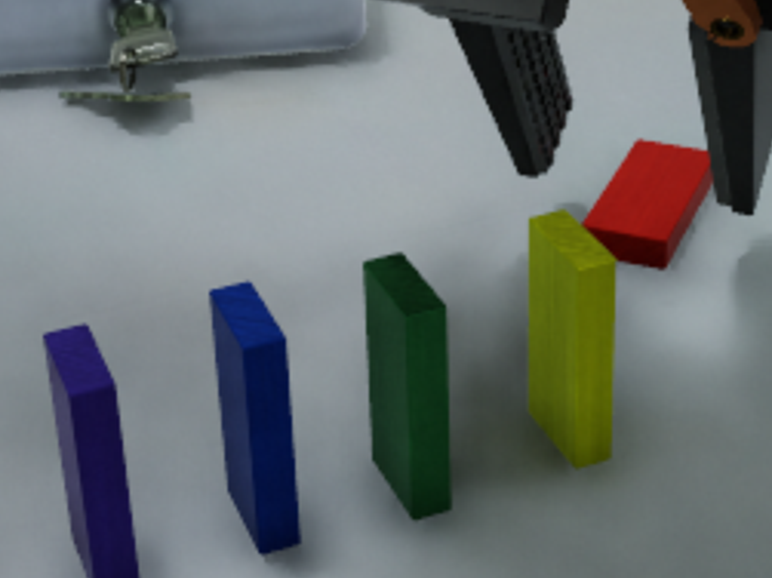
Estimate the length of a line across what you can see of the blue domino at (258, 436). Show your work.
Actual size ≈ 4.6 cm
Edge pixels: (244, 283), (269, 553)
Size in the image = √((269 − 244)² + (553 − 283)²) = 271 px
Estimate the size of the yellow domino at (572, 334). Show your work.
Actual size ≈ 4.5 cm
Edge pixels: (572, 215), (572, 464)
Size in the image = 464 − 215 = 249 px
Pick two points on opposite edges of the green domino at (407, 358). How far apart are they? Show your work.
Actual size ≈ 4.6 cm
Edge pixels: (403, 255), (415, 518)
Size in the image = √((415 − 403)² + (518 − 255)²) = 263 px
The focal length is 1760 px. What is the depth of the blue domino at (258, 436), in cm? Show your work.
Depth = focal length × actual size ÷ size in the image = 1760 × 4.6 ÷ 271 = 29.9 cm
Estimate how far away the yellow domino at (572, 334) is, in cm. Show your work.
Depth = focal length × actual size ÷ size in the image = 1760 × 4.5 ÷ 249 = 31.8 cm
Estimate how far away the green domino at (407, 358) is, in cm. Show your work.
Depth = focal length × actual size ÷ size in the image = 1760 × 4.6 ÷ 263 = 30.8 cm
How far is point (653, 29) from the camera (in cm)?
48.2
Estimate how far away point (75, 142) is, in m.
0.437
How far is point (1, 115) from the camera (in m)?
0.452
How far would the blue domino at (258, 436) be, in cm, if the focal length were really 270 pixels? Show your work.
Depth = focal length × actual size ÷ size in the image = 270 × 4.6 ÷ 271 = 4.6 cm
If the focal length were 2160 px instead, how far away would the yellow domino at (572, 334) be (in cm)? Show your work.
Depth = focal length × actual size ÷ size in the image = 2160 × 4.5 ÷ 249 = 39.0 cm
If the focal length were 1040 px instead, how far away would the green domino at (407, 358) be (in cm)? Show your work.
Depth = focal length × actual size ÷ size in the image = 1040 × 4.6 ÷ 263 = 18.2 cm
